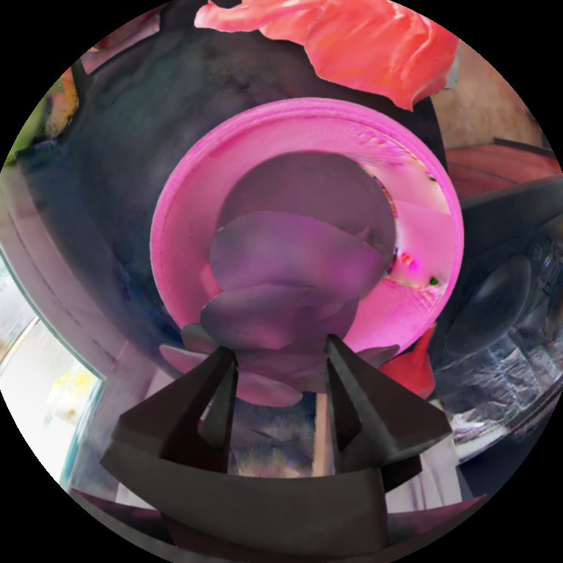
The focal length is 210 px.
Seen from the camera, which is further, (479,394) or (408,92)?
(479,394)

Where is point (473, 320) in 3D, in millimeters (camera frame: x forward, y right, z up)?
(329, 443, -91)

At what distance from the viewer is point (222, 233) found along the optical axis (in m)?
0.07

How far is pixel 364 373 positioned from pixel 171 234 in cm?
19.0

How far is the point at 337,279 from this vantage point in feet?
0.25

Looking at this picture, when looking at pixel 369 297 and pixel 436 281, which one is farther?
pixel 369 297

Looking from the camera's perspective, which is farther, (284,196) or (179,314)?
(284,196)

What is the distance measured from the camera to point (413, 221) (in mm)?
212

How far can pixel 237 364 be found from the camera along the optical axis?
4.07 inches

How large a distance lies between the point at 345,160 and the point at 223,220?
173 millimetres

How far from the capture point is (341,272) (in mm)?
75

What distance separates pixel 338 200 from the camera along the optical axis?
0.24 m

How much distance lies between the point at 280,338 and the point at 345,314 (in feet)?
0.10

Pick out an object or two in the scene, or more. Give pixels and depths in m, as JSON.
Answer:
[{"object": "big dark round pan", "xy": [465, 331], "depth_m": 0.351}, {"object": "red cupboard", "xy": [470, 147], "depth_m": 0.654}]

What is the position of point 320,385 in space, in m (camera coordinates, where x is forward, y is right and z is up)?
(0.115, 0.024, -0.064)

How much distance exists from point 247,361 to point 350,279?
0.07 metres

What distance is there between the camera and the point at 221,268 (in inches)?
2.91

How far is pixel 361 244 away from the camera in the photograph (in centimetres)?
6.6
